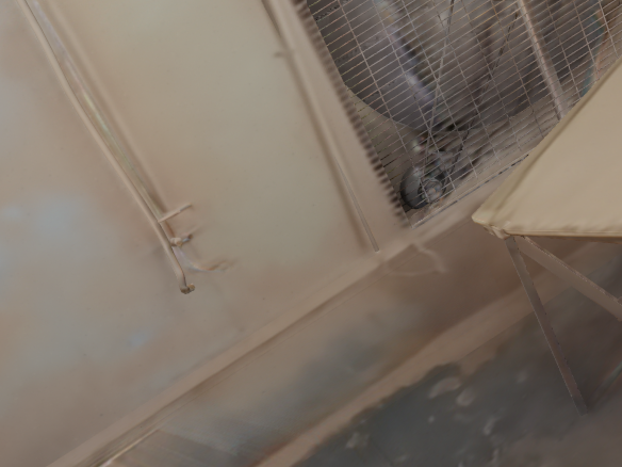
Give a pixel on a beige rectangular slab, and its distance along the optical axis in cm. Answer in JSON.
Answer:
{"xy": [547, 204], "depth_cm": 269.7}

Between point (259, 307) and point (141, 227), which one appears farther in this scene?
point (259, 307)

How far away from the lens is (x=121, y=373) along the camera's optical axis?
3.250 metres

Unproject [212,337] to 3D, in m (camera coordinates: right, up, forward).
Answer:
(-0.321, -0.338, 3.327)

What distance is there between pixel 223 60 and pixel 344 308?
0.910 meters

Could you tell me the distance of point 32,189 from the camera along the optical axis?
9.705 feet

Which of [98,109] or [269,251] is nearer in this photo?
[98,109]

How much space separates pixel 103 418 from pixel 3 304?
520 mm

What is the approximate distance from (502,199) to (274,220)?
0.784 metres

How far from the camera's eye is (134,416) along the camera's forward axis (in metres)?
3.295

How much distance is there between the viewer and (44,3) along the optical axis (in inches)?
110.59

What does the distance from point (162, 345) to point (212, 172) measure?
0.589 meters

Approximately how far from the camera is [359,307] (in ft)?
11.170

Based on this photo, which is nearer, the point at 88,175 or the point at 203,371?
the point at 88,175

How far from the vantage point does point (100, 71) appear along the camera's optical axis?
292.5 centimetres

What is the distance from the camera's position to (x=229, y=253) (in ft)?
10.675

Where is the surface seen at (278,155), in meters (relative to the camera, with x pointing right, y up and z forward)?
(-0.102, 0.244, 3.208)

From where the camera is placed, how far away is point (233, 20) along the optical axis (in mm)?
3021
